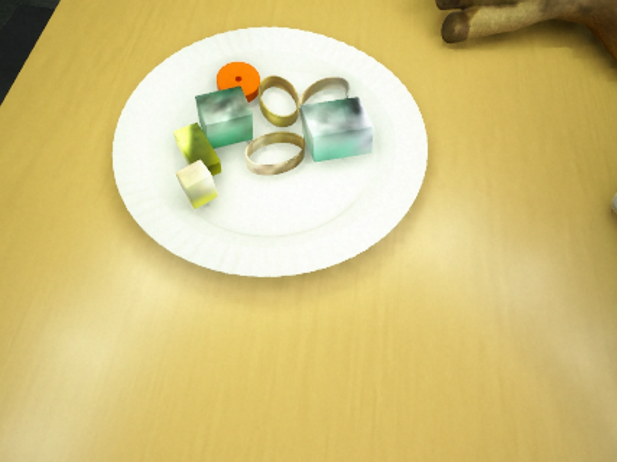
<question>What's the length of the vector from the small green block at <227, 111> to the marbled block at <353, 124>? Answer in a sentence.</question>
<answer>The small green block at <227, 111> and the marbled block at <353, 124> sit about 8.9 cm from each other.</answer>
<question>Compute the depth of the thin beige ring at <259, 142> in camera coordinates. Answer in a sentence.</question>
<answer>The thin beige ring at <259, 142> appears at a camera distance of 33.7 cm.</answer>
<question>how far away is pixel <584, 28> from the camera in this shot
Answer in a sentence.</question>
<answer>As far as I can tell, pixel <584, 28> is 42.9 cm from the camera.</answer>
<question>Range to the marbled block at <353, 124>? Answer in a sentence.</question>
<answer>From the lens, the marbled block at <353, 124> is about 32.2 cm away.</answer>
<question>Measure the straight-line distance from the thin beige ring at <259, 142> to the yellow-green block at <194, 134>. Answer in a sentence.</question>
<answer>The distance from the thin beige ring at <259, 142> to the yellow-green block at <194, 134> is 4.7 cm.</answer>
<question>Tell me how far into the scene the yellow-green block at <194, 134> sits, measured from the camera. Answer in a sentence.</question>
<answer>The yellow-green block at <194, 134> sits 32.8 cm from the camera.</answer>
